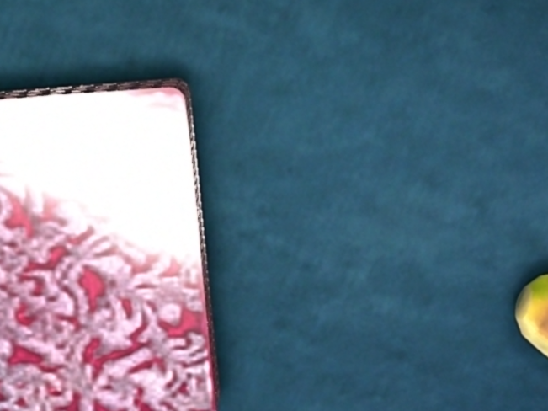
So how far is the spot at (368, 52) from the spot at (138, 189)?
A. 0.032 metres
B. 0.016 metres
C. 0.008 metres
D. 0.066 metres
D.
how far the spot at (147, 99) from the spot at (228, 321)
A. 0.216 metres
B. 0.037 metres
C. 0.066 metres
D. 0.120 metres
C.
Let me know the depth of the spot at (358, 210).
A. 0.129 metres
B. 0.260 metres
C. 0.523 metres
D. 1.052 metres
B.
